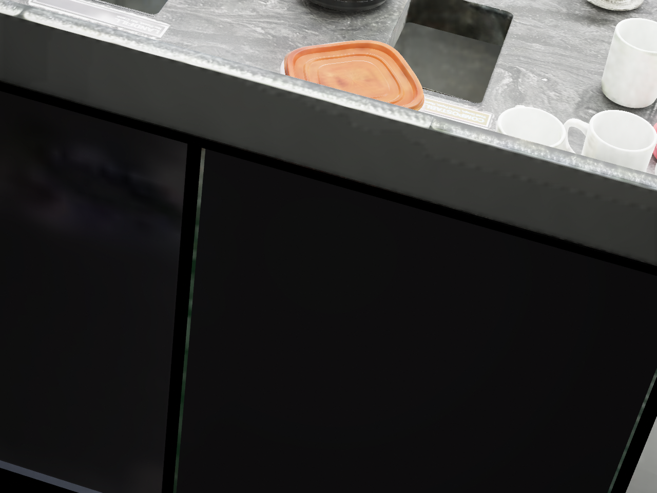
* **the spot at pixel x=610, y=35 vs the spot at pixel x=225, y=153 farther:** The spot at pixel x=610, y=35
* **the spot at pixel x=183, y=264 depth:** 1.87 m
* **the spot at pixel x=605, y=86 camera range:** 1.88 m
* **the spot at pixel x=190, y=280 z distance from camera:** 1.89 m
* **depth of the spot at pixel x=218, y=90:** 1.67 m
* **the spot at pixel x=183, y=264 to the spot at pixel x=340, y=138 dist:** 0.32 m
